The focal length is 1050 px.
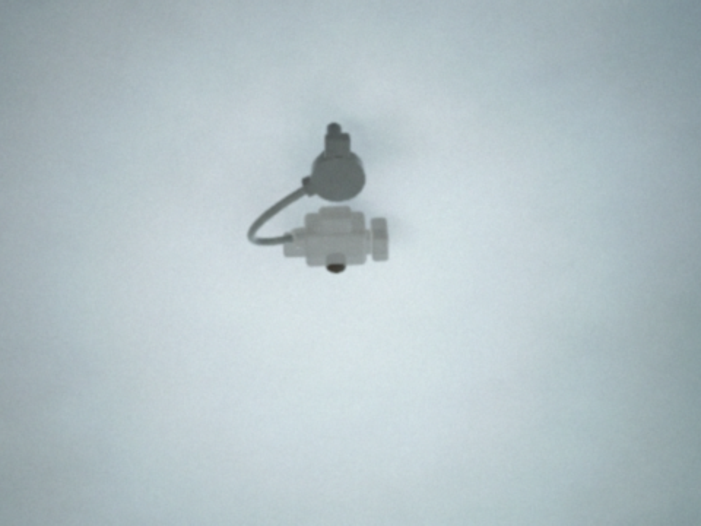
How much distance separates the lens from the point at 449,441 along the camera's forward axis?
0.24m

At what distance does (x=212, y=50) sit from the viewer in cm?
16.9

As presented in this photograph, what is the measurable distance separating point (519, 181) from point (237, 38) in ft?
0.19

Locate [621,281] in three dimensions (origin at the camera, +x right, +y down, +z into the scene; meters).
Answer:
(0.054, 0.004, 0.209)

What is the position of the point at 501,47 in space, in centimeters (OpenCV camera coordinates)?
(2.5, -3.5, 17.1)

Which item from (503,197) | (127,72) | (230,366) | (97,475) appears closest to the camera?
(127,72)

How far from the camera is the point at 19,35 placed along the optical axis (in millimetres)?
165

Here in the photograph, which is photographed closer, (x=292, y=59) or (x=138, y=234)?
(x=292, y=59)

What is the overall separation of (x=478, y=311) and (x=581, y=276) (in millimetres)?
22

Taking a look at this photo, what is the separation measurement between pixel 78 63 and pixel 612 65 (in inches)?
3.46

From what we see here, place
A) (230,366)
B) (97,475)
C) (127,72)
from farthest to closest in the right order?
(97,475)
(230,366)
(127,72)

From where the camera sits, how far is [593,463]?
249mm

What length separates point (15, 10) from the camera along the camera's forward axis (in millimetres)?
162

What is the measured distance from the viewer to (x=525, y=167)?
188 millimetres

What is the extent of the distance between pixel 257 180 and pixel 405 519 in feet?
0.36

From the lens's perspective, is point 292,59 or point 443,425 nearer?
point 292,59

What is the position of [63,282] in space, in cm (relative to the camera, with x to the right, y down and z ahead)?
(-5.5, 0.4, 20.0)

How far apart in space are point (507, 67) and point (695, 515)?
0.15 metres

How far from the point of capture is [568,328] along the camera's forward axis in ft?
0.71

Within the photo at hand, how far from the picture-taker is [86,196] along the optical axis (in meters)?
0.19

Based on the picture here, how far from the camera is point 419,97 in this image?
17.7 centimetres

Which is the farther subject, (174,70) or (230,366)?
(230,366)

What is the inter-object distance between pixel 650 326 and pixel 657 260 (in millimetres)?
19
